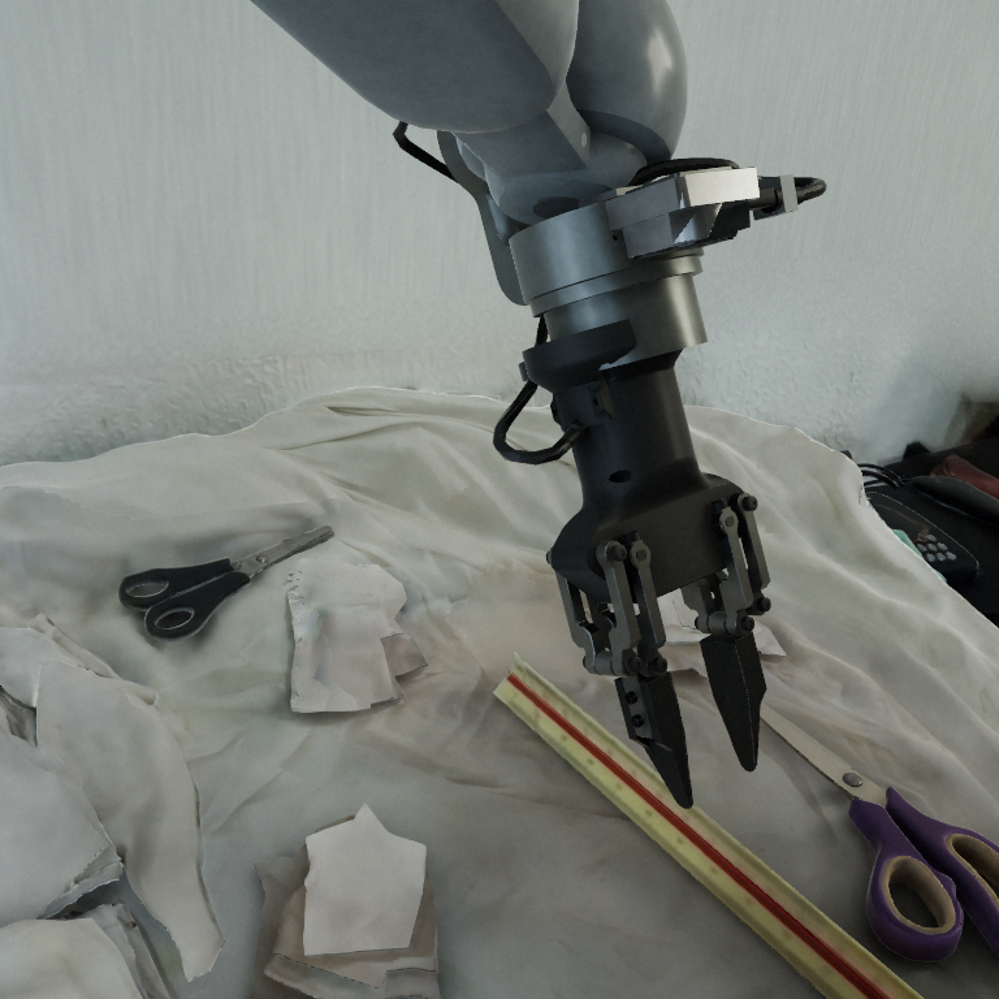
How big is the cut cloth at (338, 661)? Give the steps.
True span ≈ 4.8 cm
Edges: (293, 661), (386, 661)
Apparent span = 386 - 293 = 93 px
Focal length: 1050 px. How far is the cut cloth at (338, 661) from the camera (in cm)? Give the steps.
Distance from the camera = focal length * true span / apparent span = 1050 * 4.8 / 93 = 54.2 cm
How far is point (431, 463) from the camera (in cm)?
68.7
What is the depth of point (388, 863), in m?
0.42
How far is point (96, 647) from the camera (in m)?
0.55
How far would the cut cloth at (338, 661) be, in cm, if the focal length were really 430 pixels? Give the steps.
Distance from the camera = focal length * true span / apparent span = 430 * 4.8 / 93 = 22.2 cm
